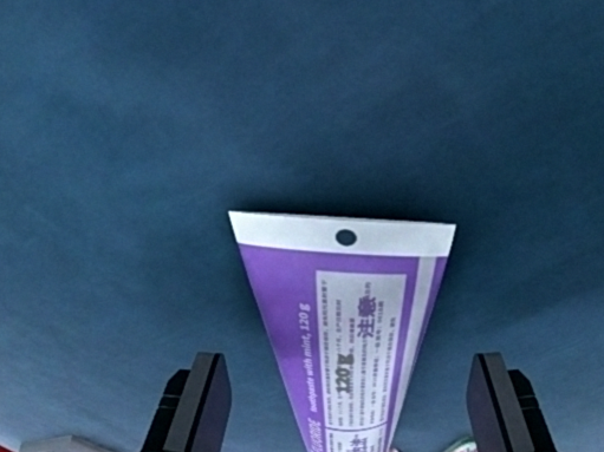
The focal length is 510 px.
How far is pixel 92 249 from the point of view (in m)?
0.140

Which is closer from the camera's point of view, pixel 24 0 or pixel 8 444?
pixel 24 0

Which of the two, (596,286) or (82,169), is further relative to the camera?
(596,286)

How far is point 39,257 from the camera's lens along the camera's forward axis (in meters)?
0.147

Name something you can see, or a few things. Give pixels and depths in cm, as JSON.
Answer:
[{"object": "toothpaste tube", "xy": [316, 289], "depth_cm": 12.4}]

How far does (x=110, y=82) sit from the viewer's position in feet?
0.319

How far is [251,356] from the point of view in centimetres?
18.0

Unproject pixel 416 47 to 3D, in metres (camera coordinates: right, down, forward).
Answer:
(0.021, -0.032, 0.087)

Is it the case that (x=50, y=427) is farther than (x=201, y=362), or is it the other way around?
(x=50, y=427)

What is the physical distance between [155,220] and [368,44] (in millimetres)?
71

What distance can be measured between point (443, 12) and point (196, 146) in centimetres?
5.8

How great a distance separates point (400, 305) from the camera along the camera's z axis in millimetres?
123

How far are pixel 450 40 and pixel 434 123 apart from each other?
1.9 cm

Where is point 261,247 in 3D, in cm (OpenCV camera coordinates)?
(-1.0, 0.5, 12.3)

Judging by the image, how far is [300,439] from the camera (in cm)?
24.9

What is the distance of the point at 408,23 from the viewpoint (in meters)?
0.083

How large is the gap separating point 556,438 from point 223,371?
215mm

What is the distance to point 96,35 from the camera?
8.9 cm
